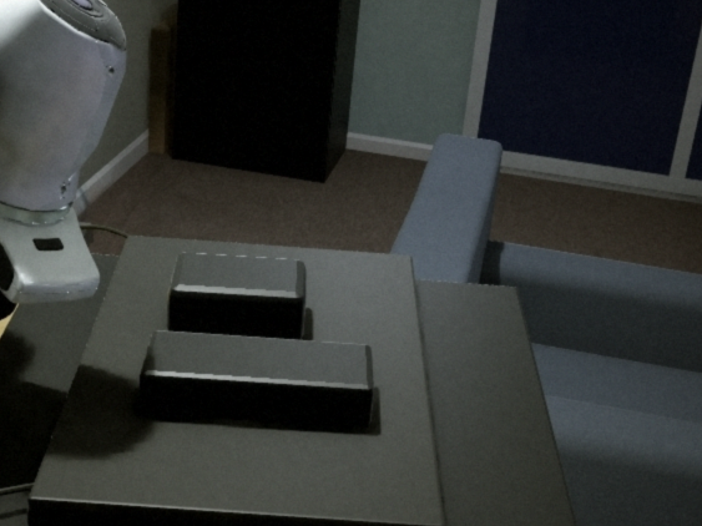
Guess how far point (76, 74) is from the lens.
~29.3 inches
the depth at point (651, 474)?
~81.1 inches
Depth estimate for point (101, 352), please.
~35.8 inches
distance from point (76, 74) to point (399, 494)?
~13.1 inches
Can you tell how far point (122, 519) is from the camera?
~29.7 inches
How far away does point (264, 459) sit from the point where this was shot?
~31.7 inches
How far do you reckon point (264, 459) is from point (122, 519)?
~4.0 inches
